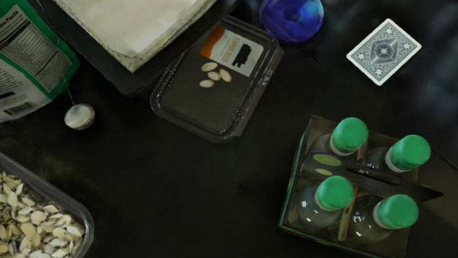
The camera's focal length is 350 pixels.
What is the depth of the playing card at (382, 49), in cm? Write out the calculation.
Physical size ≈ 6.4 cm
Edge pixels: (369, 35), (399, 68)
Apparent size = √((399 − 369)² + (68 − 35)²) = 45 px
Depth = focal length × physical size / apparent size = 350 × 6.4 / 45 = 49.8 cm
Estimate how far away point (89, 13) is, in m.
0.403
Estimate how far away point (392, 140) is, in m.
0.342
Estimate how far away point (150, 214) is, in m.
0.435
